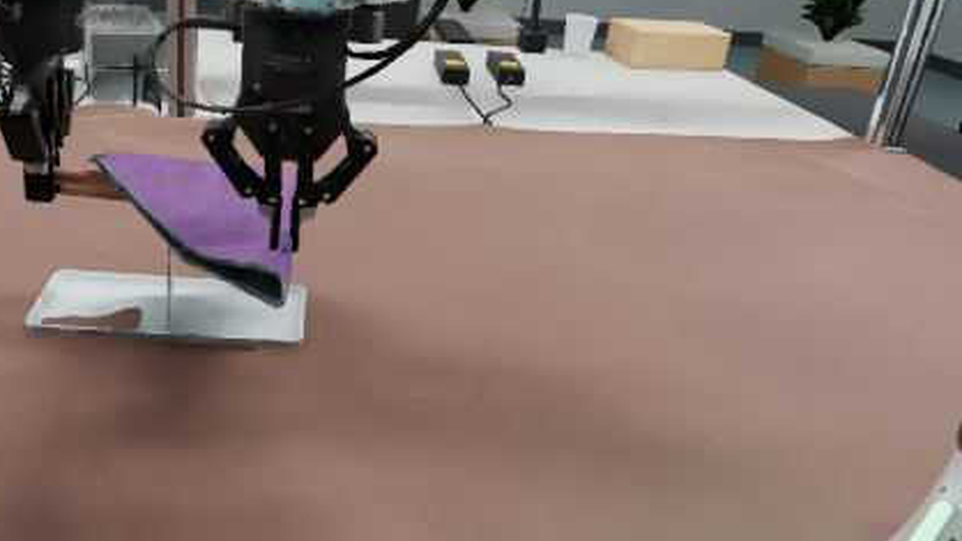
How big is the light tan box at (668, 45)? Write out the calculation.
Actual size ≈ 26.5 cm
Edges: (605, 42), (727, 48)
Size in the image = √((727 - 605)² + (48 - 42)²) = 122 px
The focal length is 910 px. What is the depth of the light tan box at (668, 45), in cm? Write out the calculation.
Distance from the camera = focal length · actual size / size in the image = 910 · 26.5 / 122 = 197.7 cm
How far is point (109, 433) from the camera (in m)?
0.675
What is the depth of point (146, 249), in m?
0.956
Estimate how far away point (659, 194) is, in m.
1.260
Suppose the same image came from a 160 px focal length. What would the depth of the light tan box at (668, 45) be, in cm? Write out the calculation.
Distance from the camera = focal length · actual size / size in the image = 160 · 26.5 / 122 = 34.8 cm
